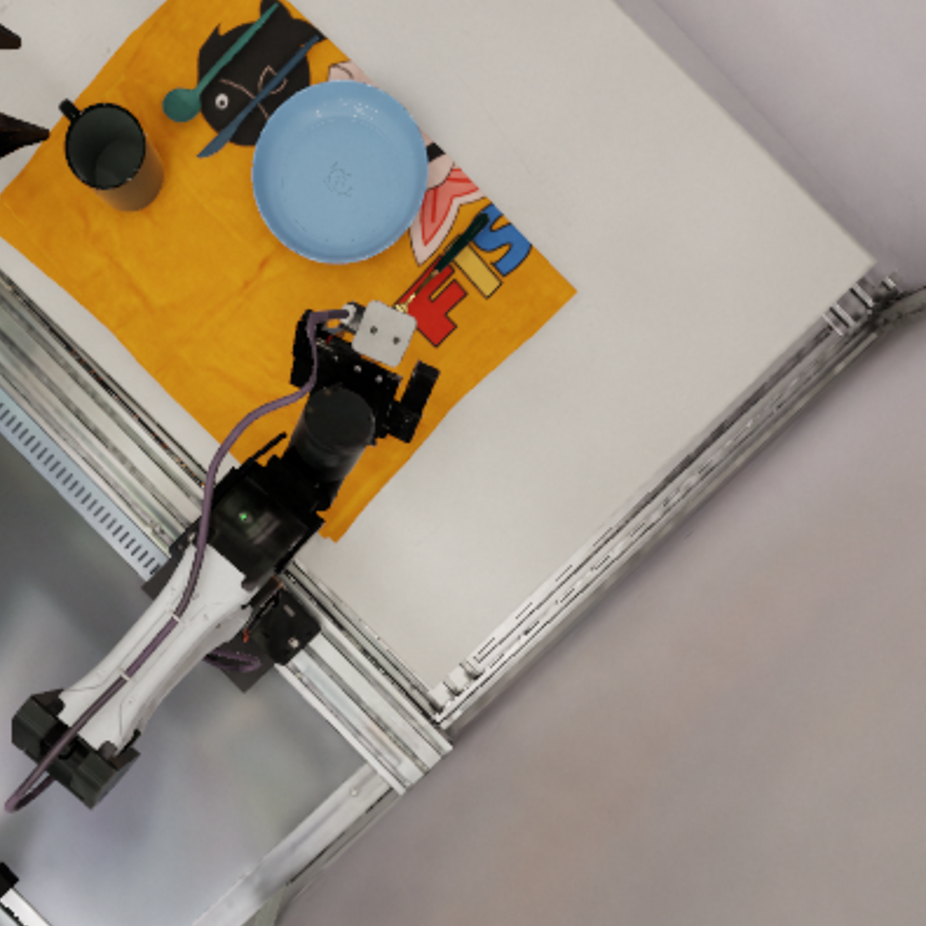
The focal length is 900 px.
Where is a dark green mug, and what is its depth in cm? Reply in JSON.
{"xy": [120, 169], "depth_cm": 105.6}
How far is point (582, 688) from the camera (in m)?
0.898
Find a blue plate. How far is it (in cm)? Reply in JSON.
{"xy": [322, 191], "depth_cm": 104.2}
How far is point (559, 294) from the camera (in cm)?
103.7
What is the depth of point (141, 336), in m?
1.076
